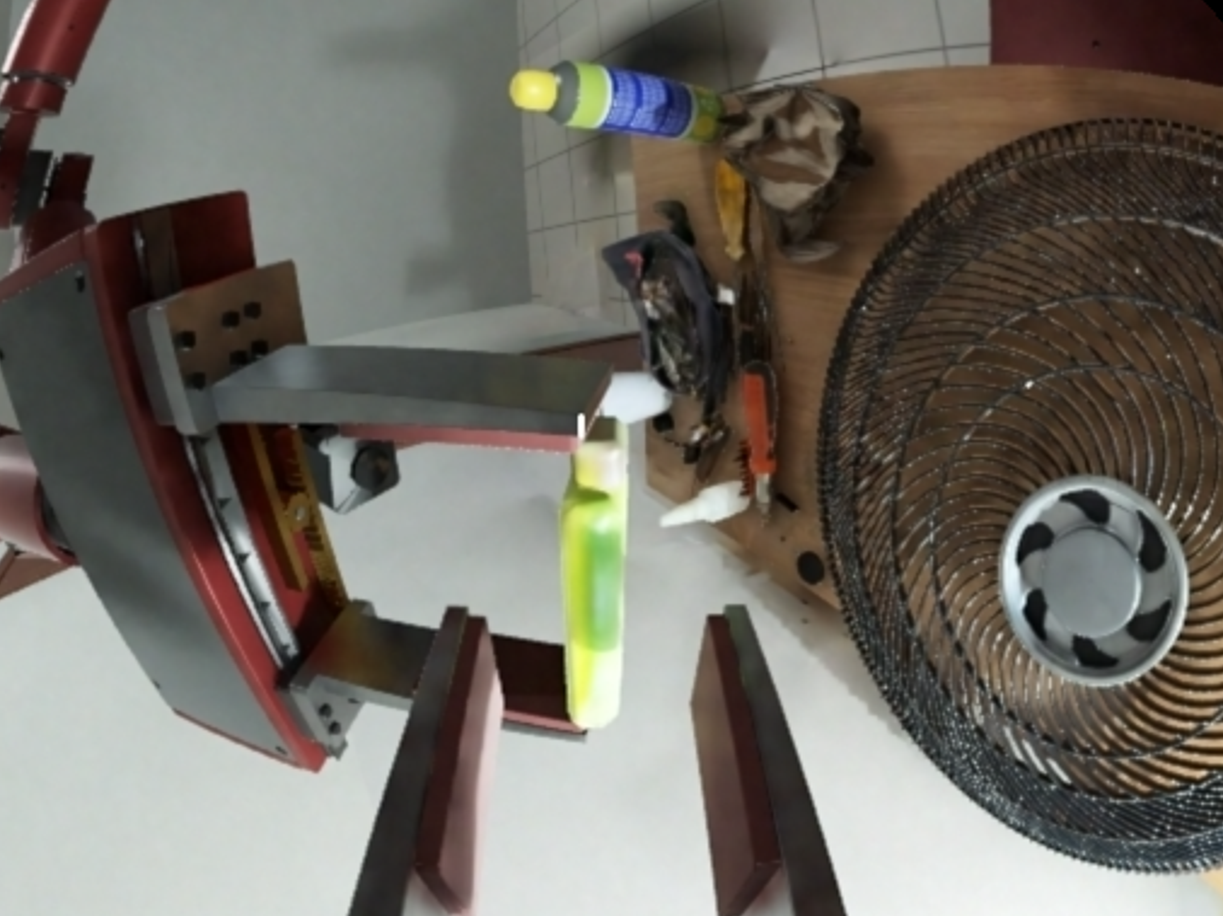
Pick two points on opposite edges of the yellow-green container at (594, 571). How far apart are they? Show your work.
Actual size ~ 1.0 cm
Edge pixels: (560, 571), (622, 571)
Size in the image = 622 - 560 = 62 px
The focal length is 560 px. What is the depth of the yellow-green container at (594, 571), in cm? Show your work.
Distance = focal length * actual size / size in the image = 560 * 1.0 / 62 = 9.0 cm
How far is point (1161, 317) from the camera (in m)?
0.20
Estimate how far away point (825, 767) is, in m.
0.46
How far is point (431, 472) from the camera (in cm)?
102.5
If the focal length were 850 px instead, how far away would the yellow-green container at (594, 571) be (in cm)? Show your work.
Distance = focal length * actual size / size in the image = 850 * 1.0 / 62 = 13.7 cm
